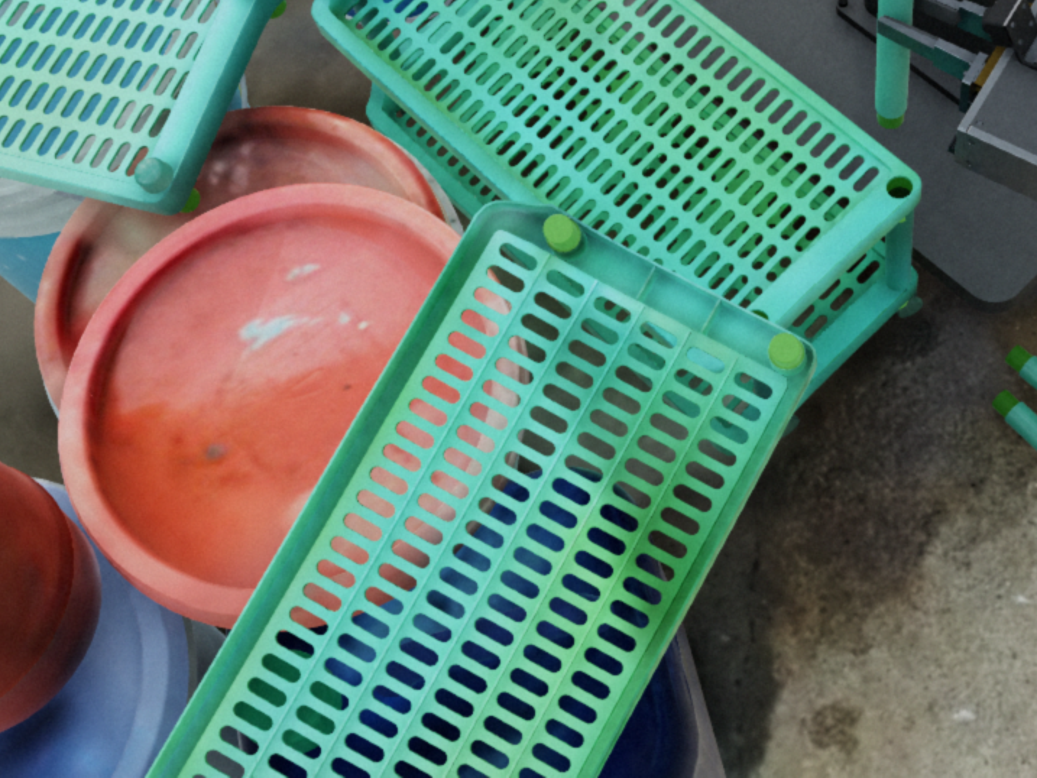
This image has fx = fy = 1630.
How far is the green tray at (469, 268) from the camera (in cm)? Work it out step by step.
True size ≈ 24.5 cm
Opposite edges: (324, 470), (657, 665)
Size in pixels = sqrt((657 - 324)^2 + (665 - 470)^2) = 386 px
Distance from the camera = focal length * true size / size in pixels = 1630 * 24.5 / 386 = 103.5 cm
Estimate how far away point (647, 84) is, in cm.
139.9
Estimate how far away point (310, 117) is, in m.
1.226
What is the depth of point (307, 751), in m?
1.025
